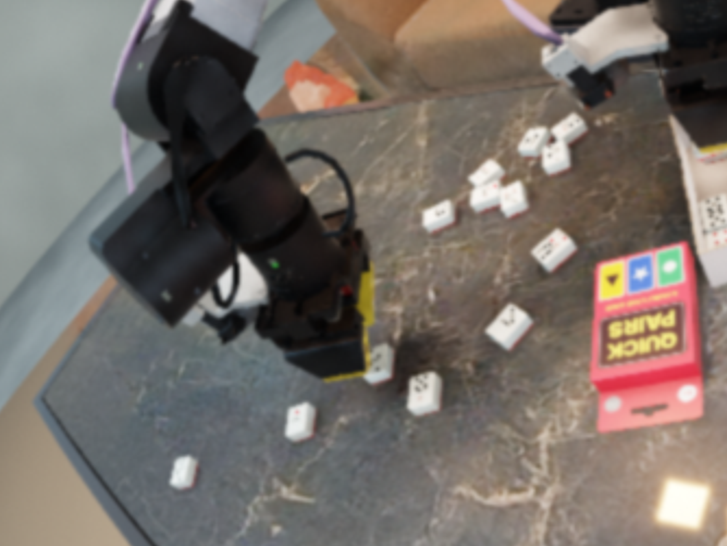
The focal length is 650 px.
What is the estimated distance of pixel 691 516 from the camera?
0.309 m

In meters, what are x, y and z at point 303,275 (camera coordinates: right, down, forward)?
(-0.039, 0.002, 0.422)

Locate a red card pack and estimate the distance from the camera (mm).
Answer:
(654, 312), 383 mm

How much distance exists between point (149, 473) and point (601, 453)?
1.578 feet

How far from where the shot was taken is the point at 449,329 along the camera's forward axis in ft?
1.714

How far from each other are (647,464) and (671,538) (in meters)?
0.050

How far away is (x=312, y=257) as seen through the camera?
0.418m

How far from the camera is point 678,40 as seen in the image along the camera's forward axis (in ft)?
1.076

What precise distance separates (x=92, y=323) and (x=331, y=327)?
729mm

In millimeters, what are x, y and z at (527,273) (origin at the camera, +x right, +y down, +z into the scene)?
(131, 1, 506)

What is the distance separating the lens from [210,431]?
63.6 centimetres

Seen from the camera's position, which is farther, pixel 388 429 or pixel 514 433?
pixel 388 429

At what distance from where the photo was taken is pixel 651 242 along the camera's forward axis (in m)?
0.442

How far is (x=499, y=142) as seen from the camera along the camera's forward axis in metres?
0.640

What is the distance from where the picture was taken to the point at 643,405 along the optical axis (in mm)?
369

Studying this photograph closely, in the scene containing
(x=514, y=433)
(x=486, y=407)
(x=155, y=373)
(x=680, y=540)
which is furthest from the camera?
(x=155, y=373)

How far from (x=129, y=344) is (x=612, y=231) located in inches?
26.68

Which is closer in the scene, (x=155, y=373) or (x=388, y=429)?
(x=388, y=429)
